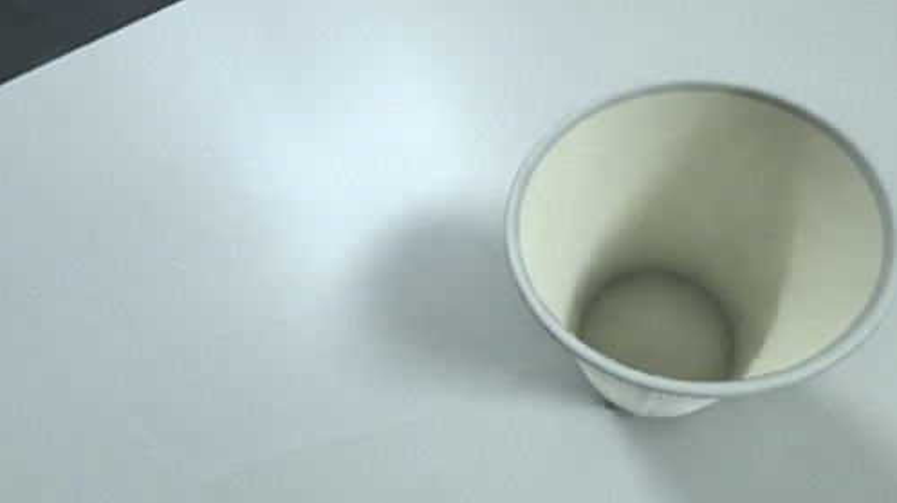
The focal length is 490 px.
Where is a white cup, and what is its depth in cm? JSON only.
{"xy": [656, 206], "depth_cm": 16.1}
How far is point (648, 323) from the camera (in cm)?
18.2
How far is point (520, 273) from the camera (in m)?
0.108
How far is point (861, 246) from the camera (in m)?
0.104
